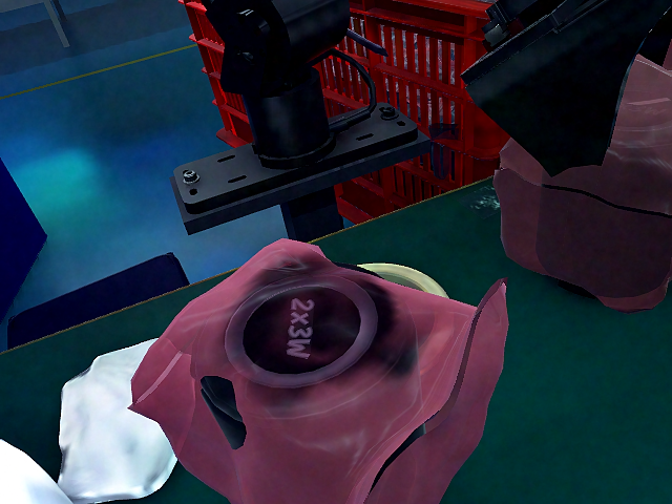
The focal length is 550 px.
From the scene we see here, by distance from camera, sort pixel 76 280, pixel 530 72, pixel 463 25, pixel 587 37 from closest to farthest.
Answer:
pixel 587 37
pixel 530 72
pixel 463 25
pixel 76 280

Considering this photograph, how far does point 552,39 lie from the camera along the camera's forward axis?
21.7 centimetres

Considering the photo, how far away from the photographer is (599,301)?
0.313 m

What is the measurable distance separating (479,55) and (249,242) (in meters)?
1.271

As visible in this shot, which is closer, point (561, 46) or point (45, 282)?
point (561, 46)

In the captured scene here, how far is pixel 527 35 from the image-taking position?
22.2cm

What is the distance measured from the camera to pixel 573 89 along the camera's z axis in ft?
0.756

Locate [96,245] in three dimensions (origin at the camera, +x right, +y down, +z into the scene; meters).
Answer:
(-0.802, -0.023, 1.845)

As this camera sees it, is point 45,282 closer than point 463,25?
No

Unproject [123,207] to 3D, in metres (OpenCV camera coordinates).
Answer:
(-0.777, -0.163, 2.016)

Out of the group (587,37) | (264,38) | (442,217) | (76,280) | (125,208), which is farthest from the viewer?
(125,208)

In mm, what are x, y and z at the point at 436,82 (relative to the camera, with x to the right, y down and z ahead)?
(107, -180, 587)

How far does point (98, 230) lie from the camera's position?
6.288 ft

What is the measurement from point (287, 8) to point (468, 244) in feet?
0.629

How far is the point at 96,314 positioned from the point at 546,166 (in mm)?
758

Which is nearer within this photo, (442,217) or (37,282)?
(442,217)

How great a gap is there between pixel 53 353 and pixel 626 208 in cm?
34.4

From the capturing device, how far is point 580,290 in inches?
12.39

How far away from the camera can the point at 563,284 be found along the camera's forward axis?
0.321 m

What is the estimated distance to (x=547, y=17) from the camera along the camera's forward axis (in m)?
0.213

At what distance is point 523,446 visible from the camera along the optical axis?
25.2 cm

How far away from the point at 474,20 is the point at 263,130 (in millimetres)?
234

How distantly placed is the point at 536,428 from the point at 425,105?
1.444 ft
